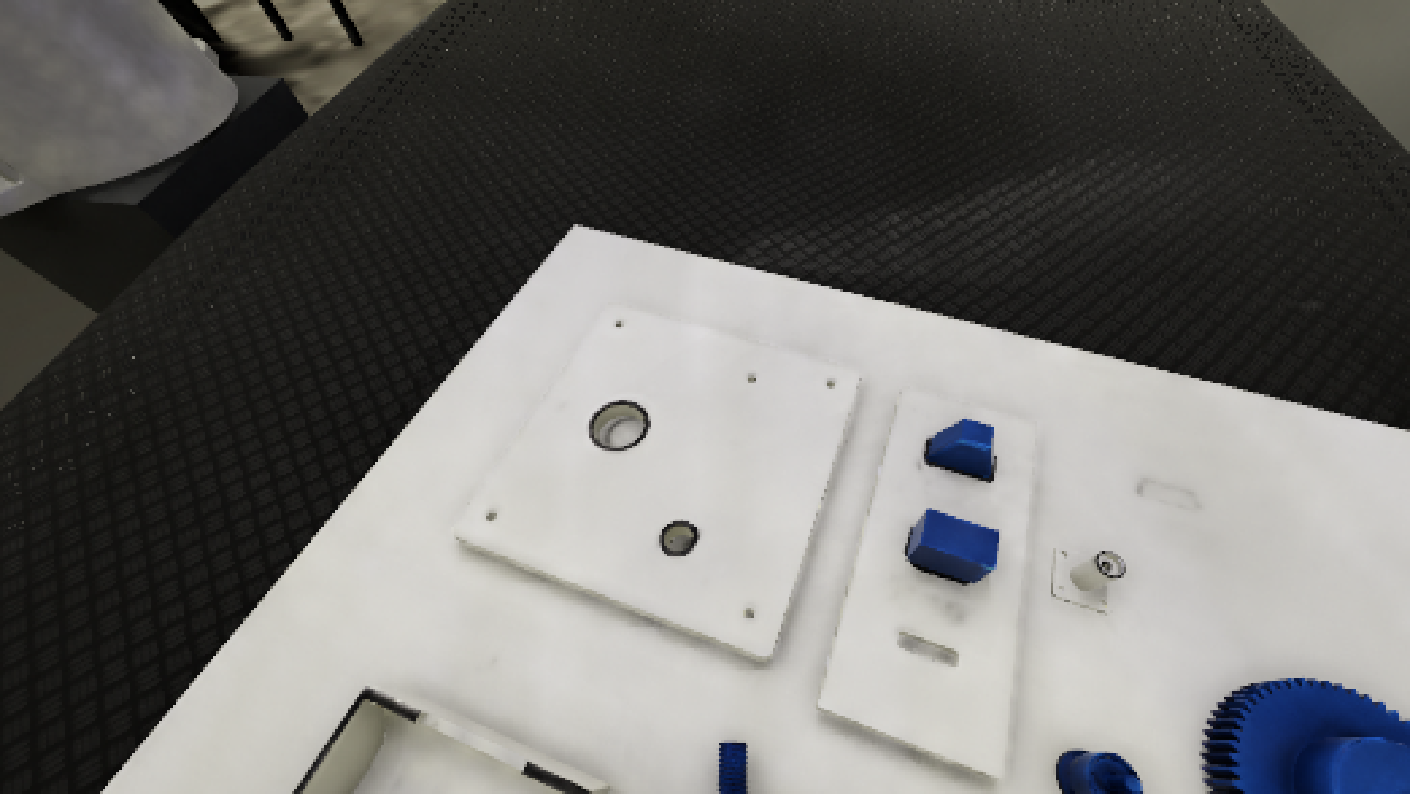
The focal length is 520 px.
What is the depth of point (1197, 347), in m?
0.224
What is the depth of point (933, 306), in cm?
23.7
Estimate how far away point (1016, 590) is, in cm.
15.6
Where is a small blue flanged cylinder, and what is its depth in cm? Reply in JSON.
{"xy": [1114, 787], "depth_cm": 12.4}
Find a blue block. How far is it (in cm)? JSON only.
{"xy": [962, 554], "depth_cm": 14.6}
